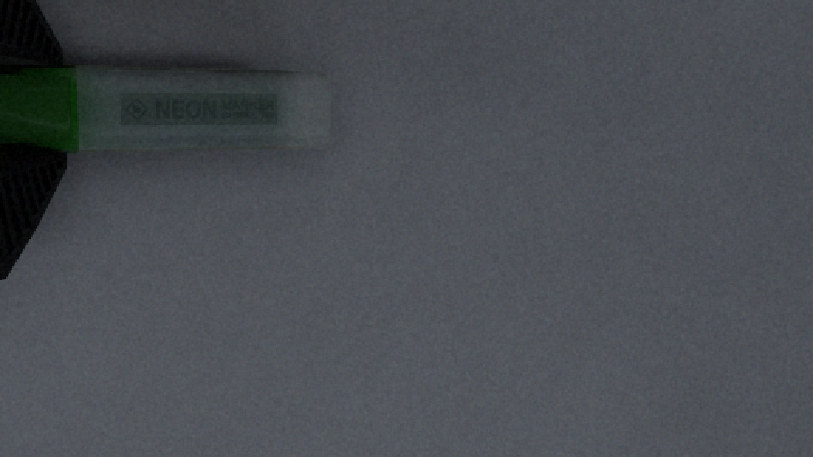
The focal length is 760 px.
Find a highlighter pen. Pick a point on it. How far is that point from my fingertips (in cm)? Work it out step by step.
Where the fingertips would meet: at (14, 109), depth ≈ 20.1 cm
Highlighter pen: at (274, 121), depth ≈ 22.2 cm
Ahead = object depth − fingertip depth = 22.2 − 20.1 = 2.1 cm
Right of the fingertips ≈ 6.8 cm
Down from the fingertips ≈ 0.2 cm
Straight-line distance = √(ahead² + right² + down²) = √(2.1² + 6.8² + 0.2²) = 7.1 cm
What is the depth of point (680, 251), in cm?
33.7
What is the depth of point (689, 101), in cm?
33.1
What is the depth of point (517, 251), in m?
0.30
